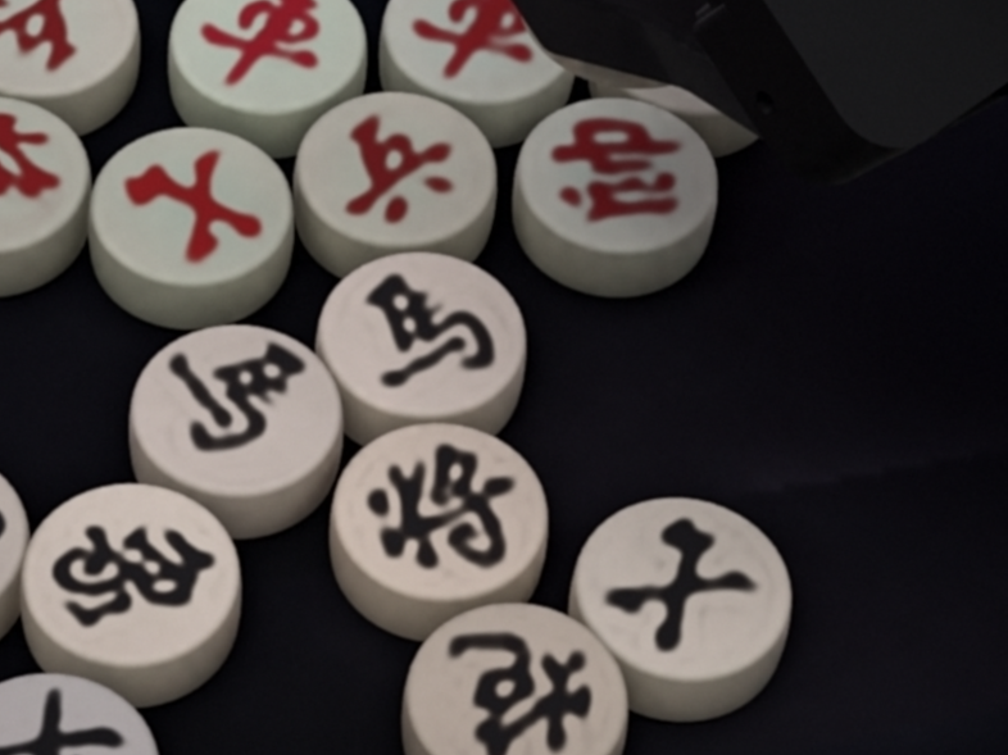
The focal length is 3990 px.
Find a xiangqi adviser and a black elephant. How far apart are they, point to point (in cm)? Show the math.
Xiangqi adviser: pixel (212, 250), depth ≈ 51.2 cm
Black elephant: pixel (135, 626), depth ≈ 47.6 cm
Gap in the image plane ≈ 4.4 cm
Depth gap = 51.2 - 47.6 = 3.6 cm
Total distance = √(gap in the image plane² + depth gap²) = √(4.4² + 3.6²) = 5.7 cm
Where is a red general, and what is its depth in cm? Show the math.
Location: (603, 209)
Edge pixels: (512, 198), (716, 198)
Apparent size = 716 - 512 = 204 px
Actual size ≈ 2.7 cm
Distance = focal length × actual size / apparent size = 3990 × 2.7 / 204 = 52.8 cm
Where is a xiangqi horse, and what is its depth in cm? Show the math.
Location: (276, 412)
Edge pixels: (145, 369), (333, 480)
Apparent size = √((333 - 145)² + (480 - 369)²) = 218 px
Actual size ≈ 2.7 cm
Distance = focal length × actual size / apparent size = 3990 × 2.7 / 218 = 49.4 cm
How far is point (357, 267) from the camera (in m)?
0.52
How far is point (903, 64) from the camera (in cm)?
34.4
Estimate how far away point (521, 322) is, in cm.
50.7
